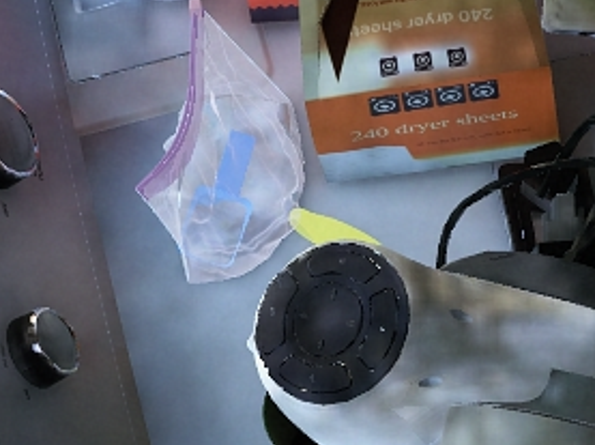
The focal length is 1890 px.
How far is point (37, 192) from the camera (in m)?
1.331
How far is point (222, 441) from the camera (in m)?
1.317
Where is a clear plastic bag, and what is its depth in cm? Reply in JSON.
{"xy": [200, 198], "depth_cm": 127.6}
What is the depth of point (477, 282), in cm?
79.7
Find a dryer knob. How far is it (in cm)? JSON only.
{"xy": [3, 145], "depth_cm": 128.0}
